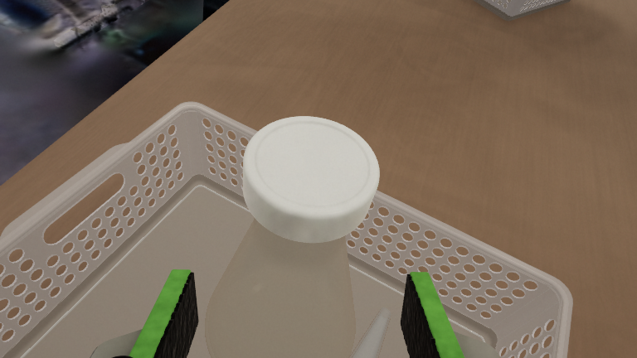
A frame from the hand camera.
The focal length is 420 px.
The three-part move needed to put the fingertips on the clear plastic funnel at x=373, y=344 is 0.043 meters to the right, 0.106 meters down and 0.076 meters forward.
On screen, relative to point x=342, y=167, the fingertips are lower.
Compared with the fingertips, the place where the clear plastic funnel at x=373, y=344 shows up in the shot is lower.
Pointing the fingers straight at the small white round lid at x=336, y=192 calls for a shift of 0.013 meters to the right and 0.031 meters up.
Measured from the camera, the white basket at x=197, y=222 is 0.339 meters away.
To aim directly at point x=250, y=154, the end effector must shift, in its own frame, up.
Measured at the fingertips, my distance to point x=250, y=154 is 0.053 meters.
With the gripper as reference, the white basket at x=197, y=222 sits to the left.
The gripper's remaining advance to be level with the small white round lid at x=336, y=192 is 0.014 meters.
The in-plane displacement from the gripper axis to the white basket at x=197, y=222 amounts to 0.087 meters to the left and 0.069 meters down.
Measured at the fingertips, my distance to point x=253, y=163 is 0.048 meters.
